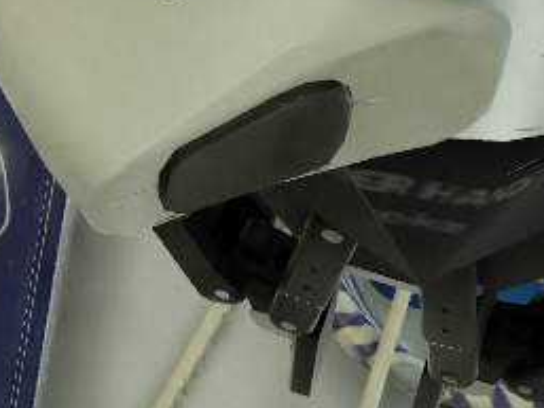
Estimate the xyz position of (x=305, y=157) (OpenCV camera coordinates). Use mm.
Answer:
(5, -7, 245)

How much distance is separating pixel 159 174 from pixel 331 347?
0.321 metres

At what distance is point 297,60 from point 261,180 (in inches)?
1.01

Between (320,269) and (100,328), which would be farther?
(100,328)

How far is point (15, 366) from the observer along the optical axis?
495 millimetres

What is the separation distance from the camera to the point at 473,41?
0.229 meters

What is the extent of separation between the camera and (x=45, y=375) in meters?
0.527

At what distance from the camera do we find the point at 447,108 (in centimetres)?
24.4

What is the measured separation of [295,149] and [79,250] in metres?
0.330

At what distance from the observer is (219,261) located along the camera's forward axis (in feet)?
1.256

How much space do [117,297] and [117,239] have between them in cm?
2.3

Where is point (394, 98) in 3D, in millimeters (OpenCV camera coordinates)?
(19, -16, 239)

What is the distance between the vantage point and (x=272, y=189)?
35.3cm

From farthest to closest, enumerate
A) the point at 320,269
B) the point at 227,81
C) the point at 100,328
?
the point at 100,328, the point at 320,269, the point at 227,81

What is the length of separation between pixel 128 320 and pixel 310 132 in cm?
32.0

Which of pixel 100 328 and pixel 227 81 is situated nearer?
pixel 227 81

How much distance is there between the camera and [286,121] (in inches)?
9.32

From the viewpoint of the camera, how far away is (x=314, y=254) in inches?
13.90

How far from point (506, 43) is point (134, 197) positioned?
0.060 m

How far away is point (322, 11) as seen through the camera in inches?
9.00

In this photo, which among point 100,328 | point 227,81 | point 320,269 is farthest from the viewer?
point 100,328

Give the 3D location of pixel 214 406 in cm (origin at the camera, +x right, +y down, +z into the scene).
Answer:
(-1.9, 6.9, 53.5)
